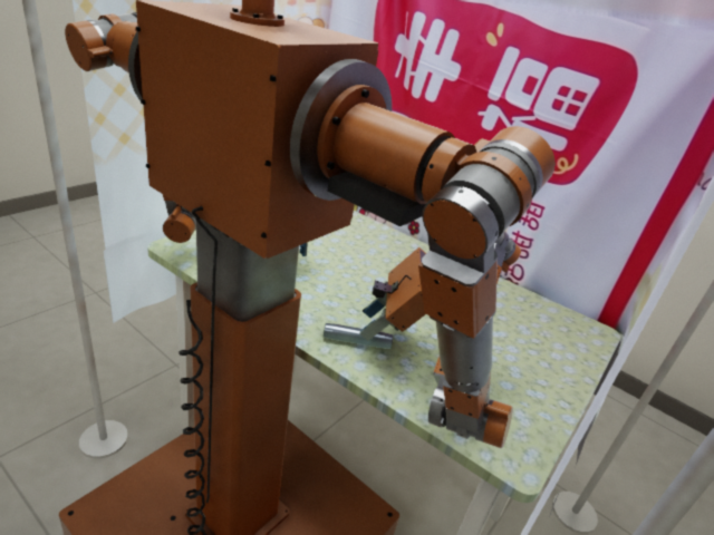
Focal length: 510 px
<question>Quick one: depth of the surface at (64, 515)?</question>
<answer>1.130 meters</answer>
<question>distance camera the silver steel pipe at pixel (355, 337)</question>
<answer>1.020 meters</answer>
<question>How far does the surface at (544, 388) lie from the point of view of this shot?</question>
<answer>1.009 meters</answer>
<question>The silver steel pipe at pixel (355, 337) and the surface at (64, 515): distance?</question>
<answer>0.777 meters</answer>
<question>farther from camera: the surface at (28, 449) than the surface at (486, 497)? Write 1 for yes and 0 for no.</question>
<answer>1</answer>
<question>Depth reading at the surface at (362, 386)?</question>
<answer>0.940 meters</answer>
